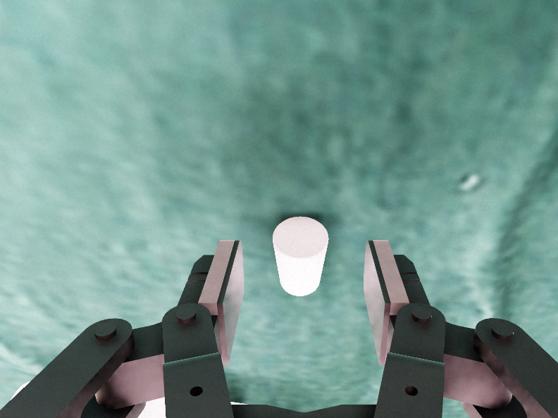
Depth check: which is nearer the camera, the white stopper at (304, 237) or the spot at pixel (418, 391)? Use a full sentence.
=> Between the white stopper at (304, 237) and the spot at pixel (418, 391), the one more in the foreground is the spot at pixel (418, 391).
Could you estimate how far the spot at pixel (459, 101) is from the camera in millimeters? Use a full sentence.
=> Measured from the camera, the spot at pixel (459, 101) is 148 mm away.
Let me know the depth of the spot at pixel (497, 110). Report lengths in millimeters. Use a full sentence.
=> As far as I can tell, the spot at pixel (497, 110) is 149 mm from the camera.
